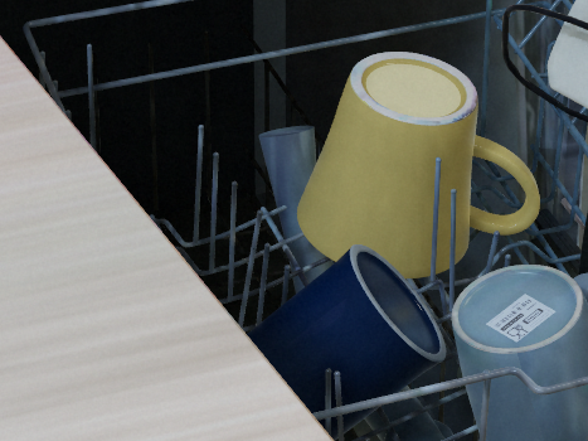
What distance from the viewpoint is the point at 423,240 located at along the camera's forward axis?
198.3cm

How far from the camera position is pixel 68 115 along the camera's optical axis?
1896 millimetres

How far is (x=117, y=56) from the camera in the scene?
8.705 feet

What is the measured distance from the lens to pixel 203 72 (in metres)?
2.69

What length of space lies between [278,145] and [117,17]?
0.60m

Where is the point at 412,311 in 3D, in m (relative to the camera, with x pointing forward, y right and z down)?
(1.879, 0.069, 0.053)

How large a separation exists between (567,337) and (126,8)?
379 millimetres

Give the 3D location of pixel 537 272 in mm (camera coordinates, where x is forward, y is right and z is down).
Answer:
(1824, 137, 29)

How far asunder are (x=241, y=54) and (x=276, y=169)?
63.9cm

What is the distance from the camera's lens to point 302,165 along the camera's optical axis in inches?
81.31

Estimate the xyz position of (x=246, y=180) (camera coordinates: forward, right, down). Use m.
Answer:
(2.771, -0.041, -0.034)

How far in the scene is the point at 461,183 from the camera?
6.512ft

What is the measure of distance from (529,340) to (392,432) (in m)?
0.15

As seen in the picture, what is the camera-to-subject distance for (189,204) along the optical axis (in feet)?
9.07

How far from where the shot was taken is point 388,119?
1945mm

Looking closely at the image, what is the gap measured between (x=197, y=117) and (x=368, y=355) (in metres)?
0.91

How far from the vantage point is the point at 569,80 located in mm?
1876
